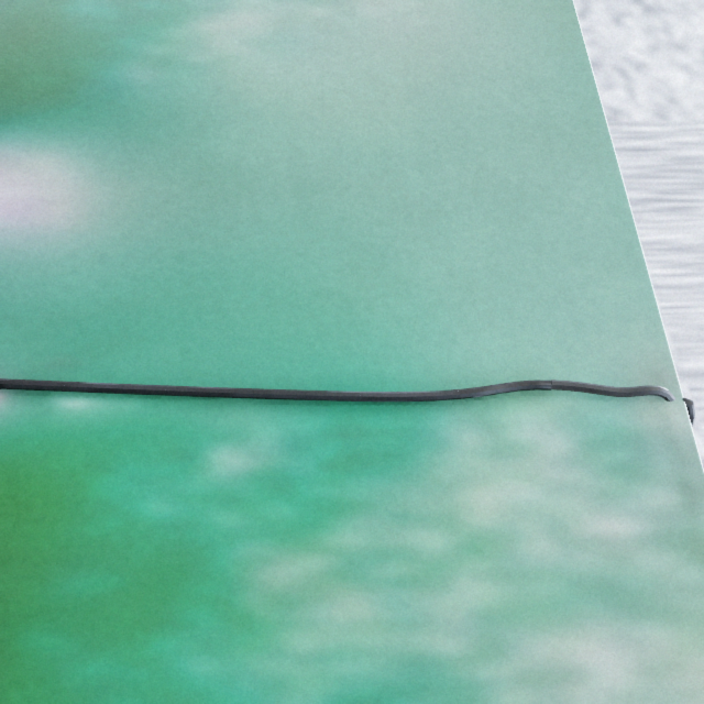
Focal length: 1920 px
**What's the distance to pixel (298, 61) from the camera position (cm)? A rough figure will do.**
Around 90 cm.

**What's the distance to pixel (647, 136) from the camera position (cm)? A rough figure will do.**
Around 218 cm.

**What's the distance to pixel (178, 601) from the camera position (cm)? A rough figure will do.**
Around 68 cm.

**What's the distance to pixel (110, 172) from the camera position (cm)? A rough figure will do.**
Around 84 cm.

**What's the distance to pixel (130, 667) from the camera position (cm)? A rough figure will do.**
Around 66 cm.

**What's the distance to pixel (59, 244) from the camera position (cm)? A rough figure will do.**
Around 80 cm.

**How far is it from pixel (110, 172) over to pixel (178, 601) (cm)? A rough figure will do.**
Around 23 cm.

